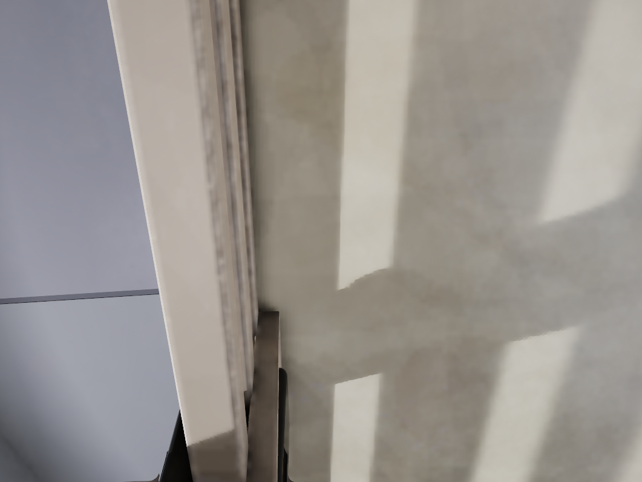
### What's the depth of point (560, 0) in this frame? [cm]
9.5 cm

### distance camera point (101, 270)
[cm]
79.1 cm

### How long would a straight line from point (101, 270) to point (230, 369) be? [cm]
79.3 cm

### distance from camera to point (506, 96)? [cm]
10.4 cm

